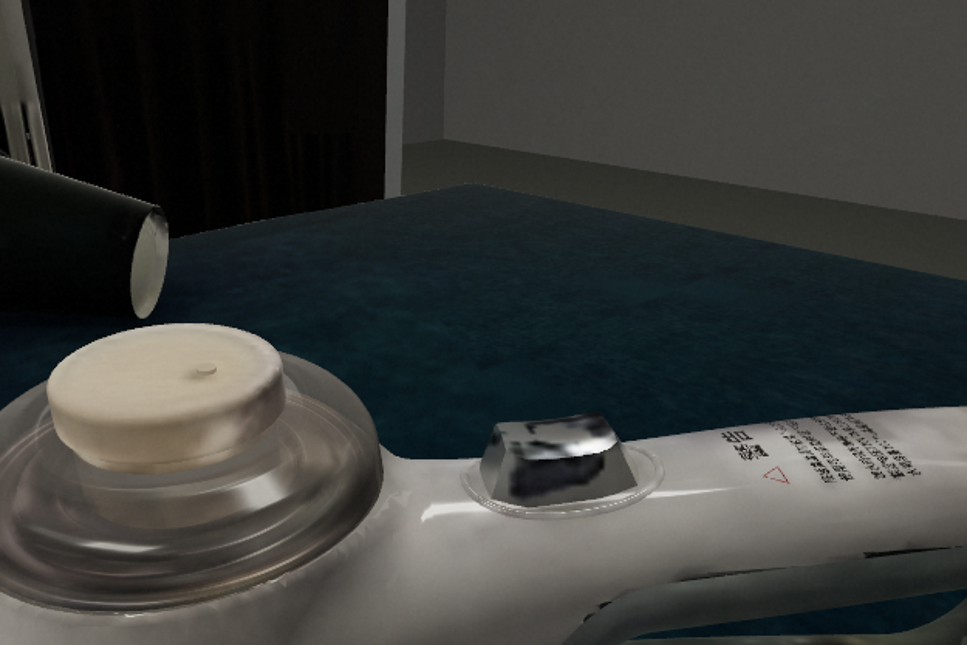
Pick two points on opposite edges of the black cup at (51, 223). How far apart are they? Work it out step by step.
Real span ≈ 7.4 cm
Edge pixels: (51, 315), (52, 171)
Span in the image = √((52 − 51)² + (315 − 171)²) = 144 px
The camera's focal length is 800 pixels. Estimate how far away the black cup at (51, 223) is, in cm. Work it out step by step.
Depth = focal length × real span ÷ span in the image = 800 × 7.4 ÷ 144 = 41.1 cm
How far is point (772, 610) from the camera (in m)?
0.117
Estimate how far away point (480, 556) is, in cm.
11.0
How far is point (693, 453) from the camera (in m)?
0.124
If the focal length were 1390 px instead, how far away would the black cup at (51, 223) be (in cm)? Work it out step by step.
Depth = focal length × real span ÷ span in the image = 1390 × 7.4 ÷ 144 = 71.4 cm
